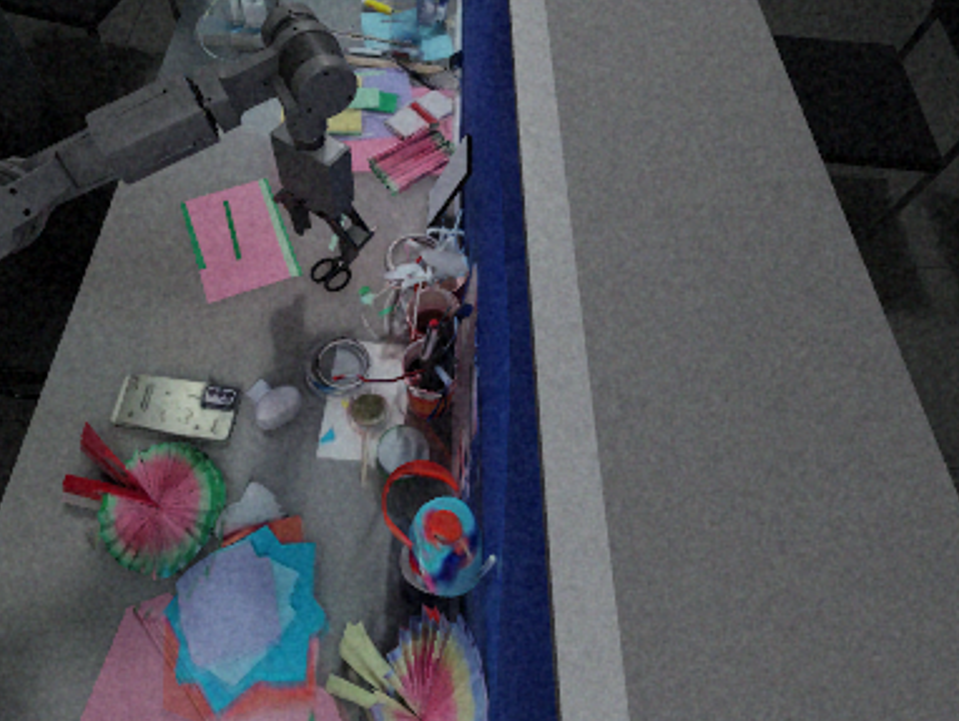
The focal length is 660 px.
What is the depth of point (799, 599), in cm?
76.8
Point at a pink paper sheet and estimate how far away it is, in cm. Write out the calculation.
Position in the image: (262, 222)
Edges: (193, 253), (284, 226)
Apparent size = √((284 - 193)² + (253 - 226)²) = 95 px
Actual size ≈ 14.8 cm
Depth = focal length · actual size / apparent size = 660 · 14.8 / 95 = 102.8 cm
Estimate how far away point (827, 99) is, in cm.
163.2
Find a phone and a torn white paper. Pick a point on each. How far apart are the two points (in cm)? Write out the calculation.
Phone: pixel (184, 418), depth ≈ 87.9 cm
Torn white paper: pixel (262, 501), depth ≈ 82.7 cm
Gap in the image plane ≈ 14.8 cm
Depth gap = 87.9 - 82.7 = 5.2 cm
Distance = √(gap in the image plane² + depth gap²) = √(14.8² + 5.2²) = 15.7 cm
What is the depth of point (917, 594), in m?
0.771
